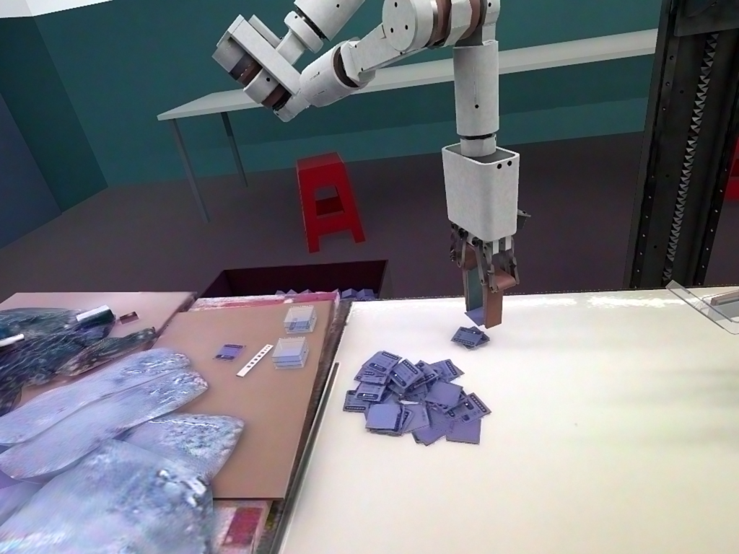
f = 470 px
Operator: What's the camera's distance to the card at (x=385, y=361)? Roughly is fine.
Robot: roughly 55 centimeters
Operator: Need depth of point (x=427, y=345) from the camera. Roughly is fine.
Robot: roughly 59 centimeters
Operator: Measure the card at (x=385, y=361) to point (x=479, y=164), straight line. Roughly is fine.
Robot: roughly 25 centimeters
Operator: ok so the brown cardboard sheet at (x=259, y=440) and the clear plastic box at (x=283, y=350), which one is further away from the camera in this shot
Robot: the clear plastic box
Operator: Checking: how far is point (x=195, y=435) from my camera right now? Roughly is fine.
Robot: roughly 47 centimeters
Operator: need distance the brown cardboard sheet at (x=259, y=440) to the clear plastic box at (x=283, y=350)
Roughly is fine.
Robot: roughly 12 centimeters
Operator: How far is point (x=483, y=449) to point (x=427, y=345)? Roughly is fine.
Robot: roughly 17 centimeters
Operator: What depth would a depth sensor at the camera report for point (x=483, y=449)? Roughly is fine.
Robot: roughly 45 centimeters
